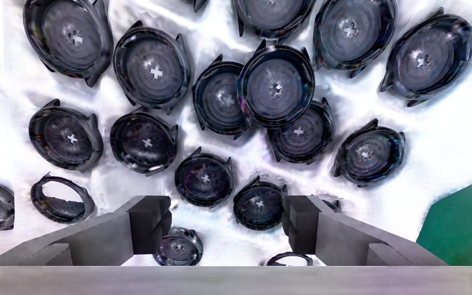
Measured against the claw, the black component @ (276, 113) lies right.
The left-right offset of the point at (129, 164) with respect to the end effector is 7.5cm left.
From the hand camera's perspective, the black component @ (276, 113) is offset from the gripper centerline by 4.8cm up.
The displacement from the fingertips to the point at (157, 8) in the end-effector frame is 4.1cm left, 10.6cm up and 3.0cm forward.
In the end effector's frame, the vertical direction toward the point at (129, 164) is up.
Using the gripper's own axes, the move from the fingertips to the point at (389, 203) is 13.0cm right, 2.5cm down and 5.0cm forward.
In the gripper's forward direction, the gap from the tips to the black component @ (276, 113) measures 3.2cm.
